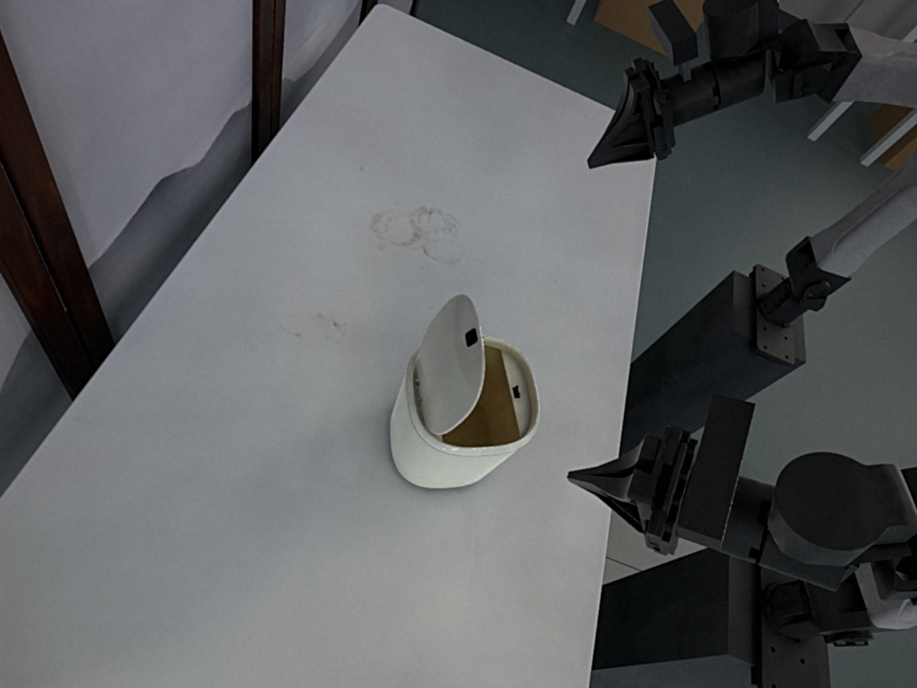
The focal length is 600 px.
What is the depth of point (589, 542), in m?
0.72
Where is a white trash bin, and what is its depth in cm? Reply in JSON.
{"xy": [484, 421], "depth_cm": 75.1}
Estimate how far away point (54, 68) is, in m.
0.53
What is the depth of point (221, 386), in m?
0.68
